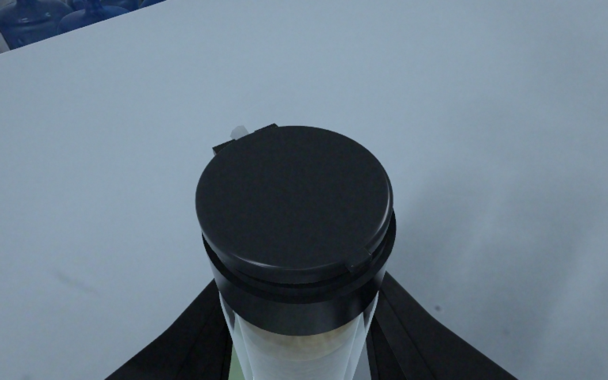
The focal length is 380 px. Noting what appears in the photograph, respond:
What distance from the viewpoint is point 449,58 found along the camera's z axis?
1.212 ft

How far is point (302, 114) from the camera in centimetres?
30.6

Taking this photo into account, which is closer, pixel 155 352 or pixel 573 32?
pixel 155 352

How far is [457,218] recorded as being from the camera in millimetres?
236

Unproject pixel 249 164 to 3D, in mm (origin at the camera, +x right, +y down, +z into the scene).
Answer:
(-10, -5, 74)

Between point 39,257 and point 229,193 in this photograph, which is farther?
point 39,257

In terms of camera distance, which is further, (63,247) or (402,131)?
(402,131)

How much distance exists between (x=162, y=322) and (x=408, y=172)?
17.7 centimetres

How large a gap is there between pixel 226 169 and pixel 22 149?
27.4cm

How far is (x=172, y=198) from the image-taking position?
9.60 inches

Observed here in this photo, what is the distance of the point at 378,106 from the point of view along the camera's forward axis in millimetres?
315

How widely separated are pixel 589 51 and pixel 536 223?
0.856 ft

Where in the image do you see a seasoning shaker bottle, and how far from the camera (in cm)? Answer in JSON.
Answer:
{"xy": [311, 203], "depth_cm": 6.7}

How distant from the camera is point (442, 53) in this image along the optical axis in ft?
1.236

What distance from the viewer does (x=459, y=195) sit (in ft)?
0.818

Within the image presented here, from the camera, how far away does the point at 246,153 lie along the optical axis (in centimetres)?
7.6

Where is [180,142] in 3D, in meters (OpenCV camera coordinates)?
(-0.090, -0.035, 0.281)

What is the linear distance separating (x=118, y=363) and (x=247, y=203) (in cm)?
15.3
